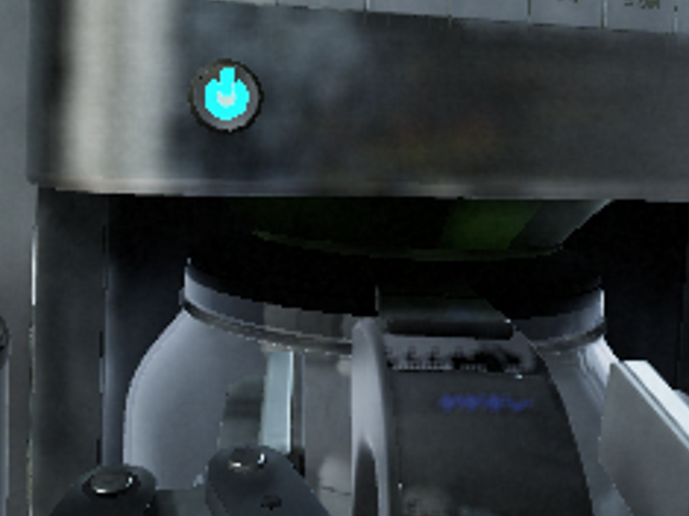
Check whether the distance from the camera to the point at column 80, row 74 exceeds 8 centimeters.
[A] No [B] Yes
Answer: B
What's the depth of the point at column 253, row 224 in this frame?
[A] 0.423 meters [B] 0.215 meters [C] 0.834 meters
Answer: B
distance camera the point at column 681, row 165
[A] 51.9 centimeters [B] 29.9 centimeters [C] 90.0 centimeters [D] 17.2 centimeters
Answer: D
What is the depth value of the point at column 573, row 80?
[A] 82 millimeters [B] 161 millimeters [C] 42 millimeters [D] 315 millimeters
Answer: B
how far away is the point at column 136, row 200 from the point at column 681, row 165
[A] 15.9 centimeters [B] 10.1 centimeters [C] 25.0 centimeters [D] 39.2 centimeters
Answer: A
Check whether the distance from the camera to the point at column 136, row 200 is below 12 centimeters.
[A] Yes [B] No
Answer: B
